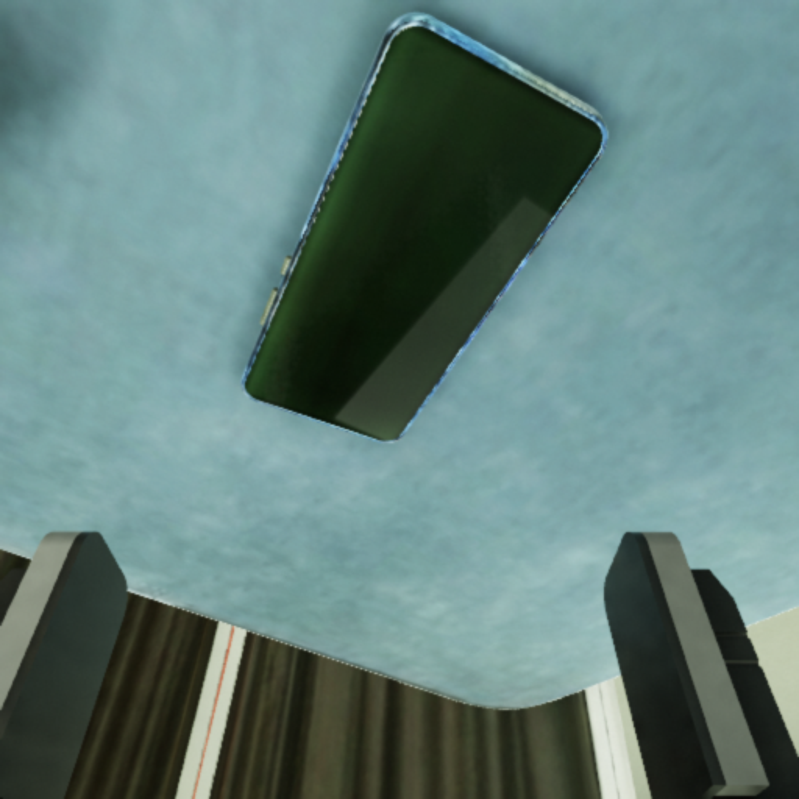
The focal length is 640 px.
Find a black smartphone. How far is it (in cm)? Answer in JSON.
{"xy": [443, 139], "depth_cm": 19.7}
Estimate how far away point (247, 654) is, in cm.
97.2
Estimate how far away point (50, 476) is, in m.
0.331
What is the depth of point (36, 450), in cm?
31.6
